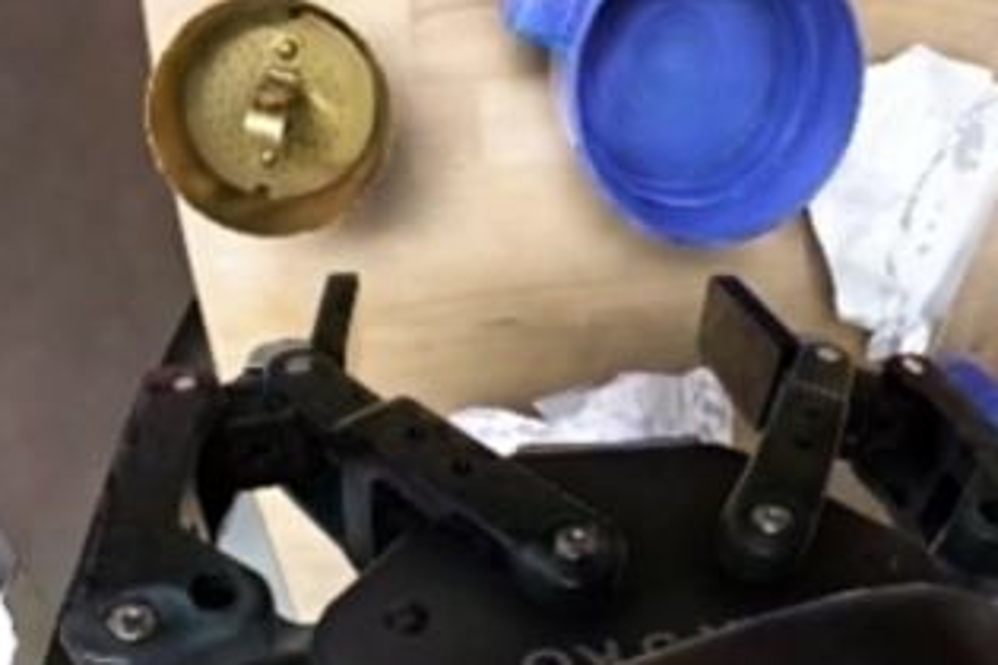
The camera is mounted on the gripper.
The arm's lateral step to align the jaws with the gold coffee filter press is 65 mm left.
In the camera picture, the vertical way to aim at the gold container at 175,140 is up.
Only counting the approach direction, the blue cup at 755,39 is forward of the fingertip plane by 88 mm.
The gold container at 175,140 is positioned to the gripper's left.
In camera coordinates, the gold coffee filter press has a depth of 188 mm.
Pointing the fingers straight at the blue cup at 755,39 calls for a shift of 102 mm right and 61 mm up.
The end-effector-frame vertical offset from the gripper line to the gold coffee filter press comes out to 50 mm up.
